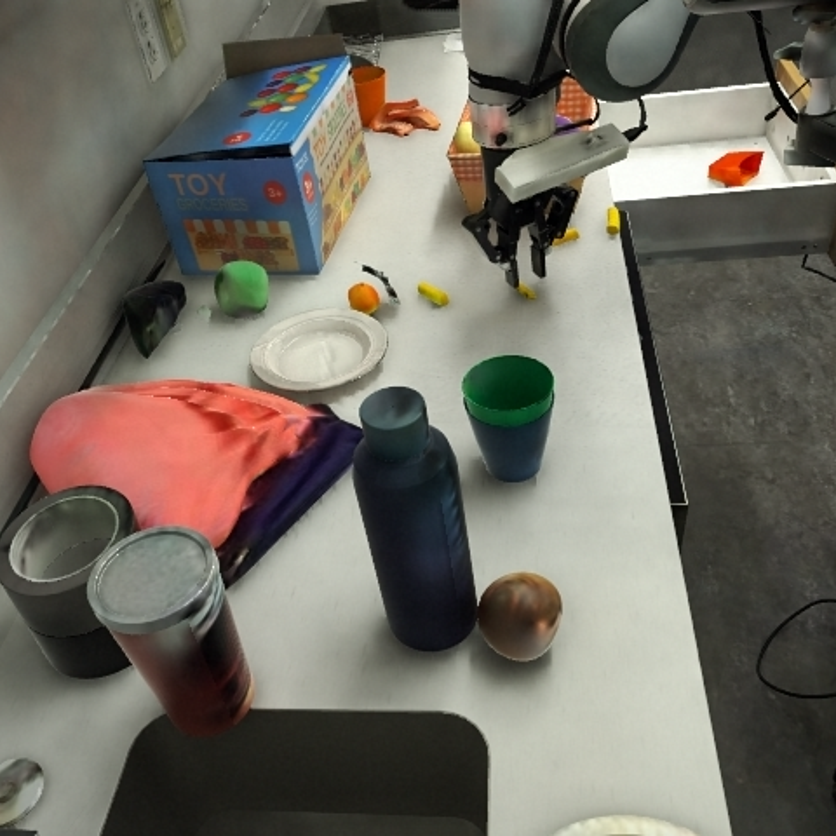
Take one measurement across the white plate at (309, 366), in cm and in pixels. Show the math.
Actual span: about 15.7 cm
Opposite edges: (250, 367), (388, 332)
Span in the image = sqrt((388 - 250)^2 + (367 - 332)^2) = 142 px
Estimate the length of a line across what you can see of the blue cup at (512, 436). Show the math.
Actual span: about 6.3 cm
Opposite edges: (475, 439), (548, 435)
Span in the image = sqrt((548 - 475)^2 + (439 - 435)^2) = 73 px
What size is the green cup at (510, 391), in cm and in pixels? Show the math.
Actual span: about 7.7 cm
Opposite edges: (463, 391), (551, 391)
Span in the image = 551 - 463 = 88 px
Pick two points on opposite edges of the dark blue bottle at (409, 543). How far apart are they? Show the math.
Actual span: about 6.9 cm
Opposite edges: (371, 551), (466, 532)
Span in the image = sqrt((466 - 371)^2 + (551 - 532)^2) = 97 px
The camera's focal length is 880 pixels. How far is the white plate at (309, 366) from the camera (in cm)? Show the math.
Depth = focal length * actual span / span in the image = 880 * 15.7 / 142 = 97.3 cm
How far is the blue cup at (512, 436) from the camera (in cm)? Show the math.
Depth = focal length * actual span / span in the image = 880 * 6.3 / 73 = 75.9 cm
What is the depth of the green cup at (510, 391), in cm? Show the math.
Depth = focal length * actual span / span in the image = 880 * 7.7 / 88 = 77.0 cm
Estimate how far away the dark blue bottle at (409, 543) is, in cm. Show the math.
Depth = focal length * actual span / span in the image = 880 * 6.9 / 97 = 62.6 cm
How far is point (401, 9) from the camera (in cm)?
197.1
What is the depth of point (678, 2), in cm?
75.5
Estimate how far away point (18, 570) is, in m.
0.688
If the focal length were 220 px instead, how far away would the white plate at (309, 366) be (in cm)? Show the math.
Depth = focal length * actual span / span in the image = 220 * 15.7 / 142 = 24.3 cm
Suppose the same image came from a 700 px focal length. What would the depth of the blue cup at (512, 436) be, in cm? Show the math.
Depth = focal length * actual span / span in the image = 700 * 6.3 / 73 = 60.4 cm
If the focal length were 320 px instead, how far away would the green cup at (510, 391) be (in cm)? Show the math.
Depth = focal length * actual span / span in the image = 320 * 7.7 / 88 = 28.0 cm
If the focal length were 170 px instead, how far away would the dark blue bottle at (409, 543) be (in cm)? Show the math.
Depth = focal length * actual span / span in the image = 170 * 6.9 / 97 = 12.1 cm
